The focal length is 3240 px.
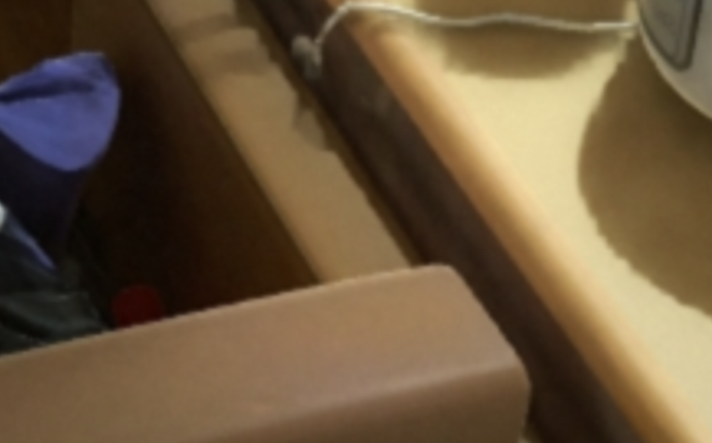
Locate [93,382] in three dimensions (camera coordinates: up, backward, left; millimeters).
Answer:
(-84, -1702, 138)

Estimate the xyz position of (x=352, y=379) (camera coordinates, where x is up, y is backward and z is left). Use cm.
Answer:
(-8.3, -171.5, 0.2)

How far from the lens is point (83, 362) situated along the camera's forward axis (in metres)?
1.715

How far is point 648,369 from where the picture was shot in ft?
6.084

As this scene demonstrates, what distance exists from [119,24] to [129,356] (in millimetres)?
624

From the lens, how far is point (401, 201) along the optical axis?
2.156 metres

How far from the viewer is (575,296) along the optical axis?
1905mm

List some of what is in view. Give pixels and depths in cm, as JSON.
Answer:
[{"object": "white cord", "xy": [306, 63], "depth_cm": 218.9}]

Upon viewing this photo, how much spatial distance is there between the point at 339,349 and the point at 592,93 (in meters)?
0.396

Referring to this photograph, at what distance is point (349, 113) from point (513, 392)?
51.7 centimetres

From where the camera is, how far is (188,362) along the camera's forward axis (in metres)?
1.720

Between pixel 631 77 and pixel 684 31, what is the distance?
0.302 ft

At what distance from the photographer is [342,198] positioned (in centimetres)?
208.4

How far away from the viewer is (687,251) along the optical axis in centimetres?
194.5

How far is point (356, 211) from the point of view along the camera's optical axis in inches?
81.69
